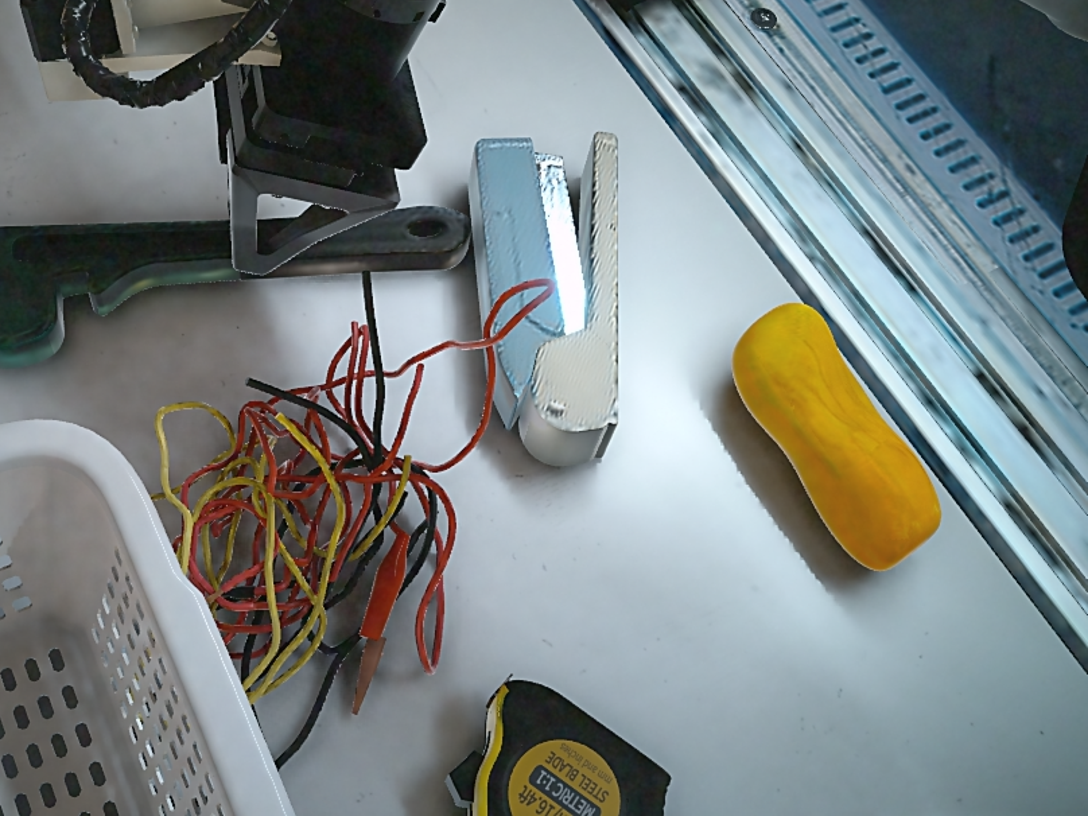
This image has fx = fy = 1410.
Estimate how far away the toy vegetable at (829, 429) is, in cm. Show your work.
True size ~ 11.2 cm
Edge pixels: (756, 320), (912, 552)
Size in the image = sqrt((912 - 756)**2 + (552 - 320)**2) = 280 px
Depth = focal length * true size / size in the image = 1410 * 11.2 / 280 = 56.4 cm
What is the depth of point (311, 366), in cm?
61.4
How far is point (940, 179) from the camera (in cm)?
67.4
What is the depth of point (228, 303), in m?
0.626
